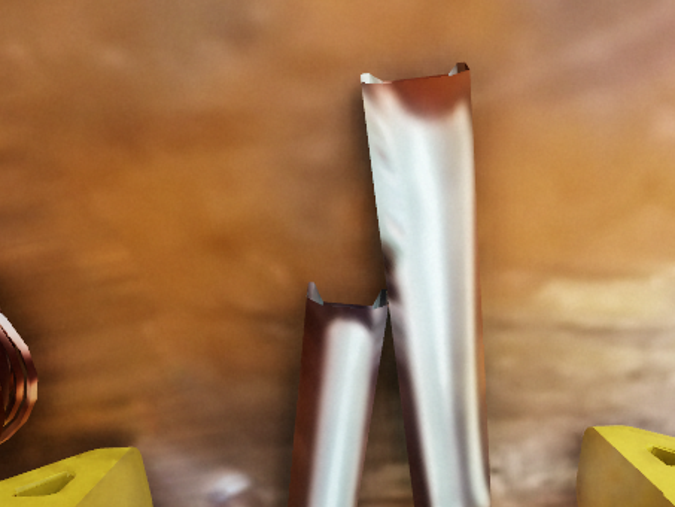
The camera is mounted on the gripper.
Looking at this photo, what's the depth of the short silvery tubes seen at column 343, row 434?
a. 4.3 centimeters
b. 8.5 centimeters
b
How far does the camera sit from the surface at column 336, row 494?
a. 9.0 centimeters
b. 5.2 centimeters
a
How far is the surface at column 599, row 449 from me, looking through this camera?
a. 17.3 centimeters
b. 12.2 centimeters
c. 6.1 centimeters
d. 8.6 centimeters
d
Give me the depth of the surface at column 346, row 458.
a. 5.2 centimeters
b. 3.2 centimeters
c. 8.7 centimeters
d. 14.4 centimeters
c
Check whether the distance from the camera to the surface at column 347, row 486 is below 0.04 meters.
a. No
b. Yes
a
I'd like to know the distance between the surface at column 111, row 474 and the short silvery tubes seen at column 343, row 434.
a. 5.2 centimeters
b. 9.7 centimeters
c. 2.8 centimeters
c
